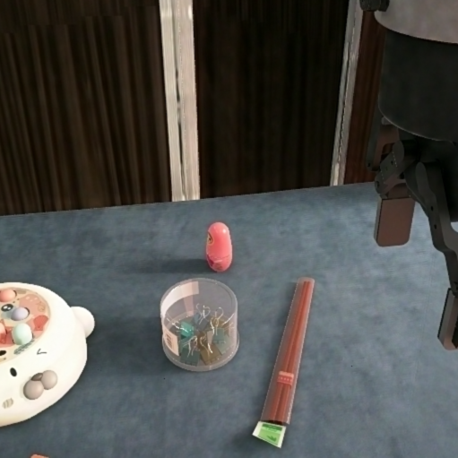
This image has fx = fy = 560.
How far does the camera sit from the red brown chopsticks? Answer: 63.4 centimetres.
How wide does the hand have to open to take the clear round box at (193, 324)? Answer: 9.2 centimetres.
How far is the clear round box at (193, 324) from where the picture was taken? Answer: 66.1 centimetres.
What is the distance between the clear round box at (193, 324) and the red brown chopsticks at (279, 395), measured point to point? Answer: 12.5 centimetres.
